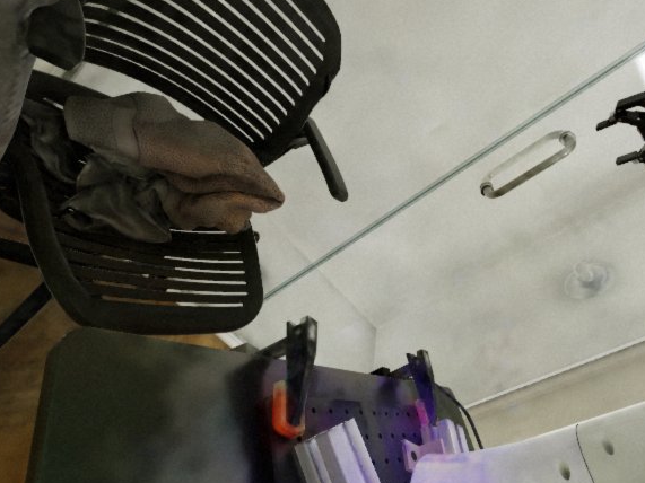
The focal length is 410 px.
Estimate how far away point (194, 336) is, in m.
1.259
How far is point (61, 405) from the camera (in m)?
0.238
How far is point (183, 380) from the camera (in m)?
0.308
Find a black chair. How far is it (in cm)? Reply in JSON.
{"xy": [54, 38], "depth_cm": 39.9}
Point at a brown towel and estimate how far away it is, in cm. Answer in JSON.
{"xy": [198, 184], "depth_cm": 69.7}
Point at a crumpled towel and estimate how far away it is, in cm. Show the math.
Position in the image: (103, 196)
Edge pixels: (65, 221), (110, 150)
Size in pixels = √((110 - 65)² + (221 - 150)²) = 84 px
True size ≈ 12.4 cm
Distance = focal length · true size / size in pixels = 410 · 12.4 / 84 = 60.5 cm
